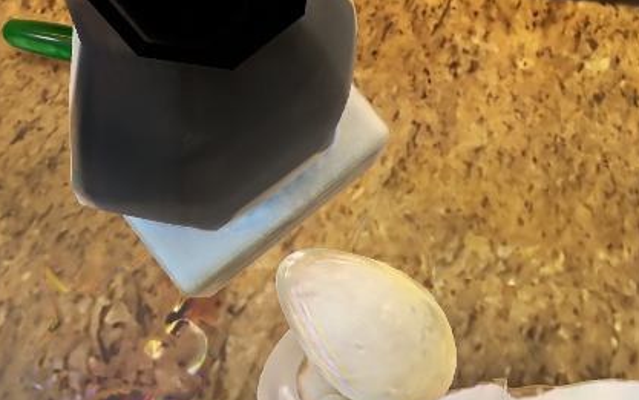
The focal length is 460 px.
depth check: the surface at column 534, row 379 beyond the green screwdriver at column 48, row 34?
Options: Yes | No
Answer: No
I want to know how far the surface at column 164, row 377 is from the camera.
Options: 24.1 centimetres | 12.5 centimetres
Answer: 24.1 centimetres
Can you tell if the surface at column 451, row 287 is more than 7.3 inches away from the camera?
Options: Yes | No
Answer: Yes
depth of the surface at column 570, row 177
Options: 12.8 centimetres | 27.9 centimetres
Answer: 27.9 centimetres
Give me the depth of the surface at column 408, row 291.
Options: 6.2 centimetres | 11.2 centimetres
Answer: 11.2 centimetres
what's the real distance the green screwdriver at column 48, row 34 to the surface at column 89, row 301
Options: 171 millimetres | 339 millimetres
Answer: 171 millimetres
